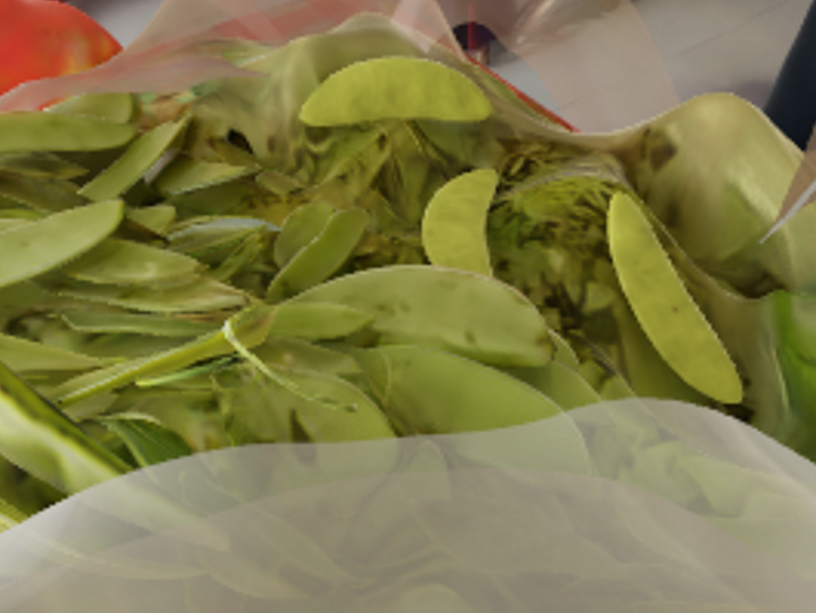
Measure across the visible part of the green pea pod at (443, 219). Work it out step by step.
Physical size ≈ 2.4 cm
Edges: (421, 218), (486, 223)
Apparent size = √((486 - 421)² + (223 - 218)²) = 65 px
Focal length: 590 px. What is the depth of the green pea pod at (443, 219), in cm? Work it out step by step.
Distance from the camera = focal length · physical size / apparent size = 590 · 2.4 / 65 = 21.8 cm
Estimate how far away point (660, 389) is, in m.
0.217
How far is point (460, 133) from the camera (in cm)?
26.7
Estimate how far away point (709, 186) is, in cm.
24.6
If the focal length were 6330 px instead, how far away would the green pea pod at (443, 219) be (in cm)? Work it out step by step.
Distance from the camera = focal length · physical size / apparent size = 6330 · 2.4 / 65 = 233.7 cm
